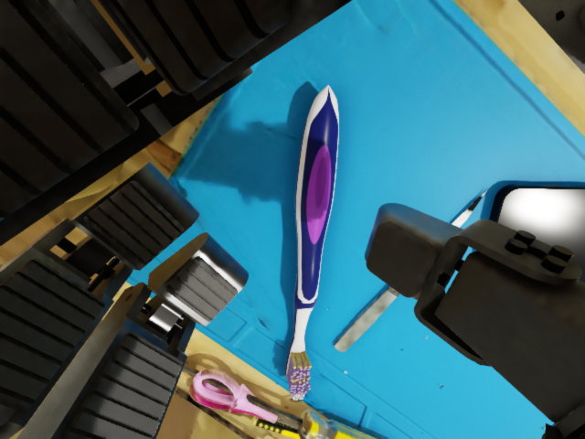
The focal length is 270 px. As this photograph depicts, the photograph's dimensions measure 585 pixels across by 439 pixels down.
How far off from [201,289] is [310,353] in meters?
0.133

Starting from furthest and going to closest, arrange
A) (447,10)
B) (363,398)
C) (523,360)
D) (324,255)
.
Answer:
(363,398) → (324,255) → (447,10) → (523,360)

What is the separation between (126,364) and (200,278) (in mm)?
29

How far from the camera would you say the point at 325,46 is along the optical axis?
12.8 cm

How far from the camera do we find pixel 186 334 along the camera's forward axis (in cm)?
9.6

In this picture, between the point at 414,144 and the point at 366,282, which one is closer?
the point at 414,144

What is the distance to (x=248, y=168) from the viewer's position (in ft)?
0.499

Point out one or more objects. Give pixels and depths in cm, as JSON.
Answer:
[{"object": "pink scissors", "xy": [200, 390], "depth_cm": 20.1}, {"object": "clear yellow screwdriver", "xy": [309, 429], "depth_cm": 19.2}]

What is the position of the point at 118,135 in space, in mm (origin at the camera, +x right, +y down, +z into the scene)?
(-19, -9, 29)

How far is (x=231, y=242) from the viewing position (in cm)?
16.9

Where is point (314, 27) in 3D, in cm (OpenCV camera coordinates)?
(1.1, -9.0, 12.6)

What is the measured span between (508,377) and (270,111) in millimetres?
137

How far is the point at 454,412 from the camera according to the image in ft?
0.642

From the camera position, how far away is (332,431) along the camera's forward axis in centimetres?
19.6

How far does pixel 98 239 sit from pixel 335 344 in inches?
6.21

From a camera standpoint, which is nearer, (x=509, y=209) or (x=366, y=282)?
(x=509, y=209)

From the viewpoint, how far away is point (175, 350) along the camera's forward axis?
9.1 cm

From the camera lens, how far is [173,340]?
96 mm
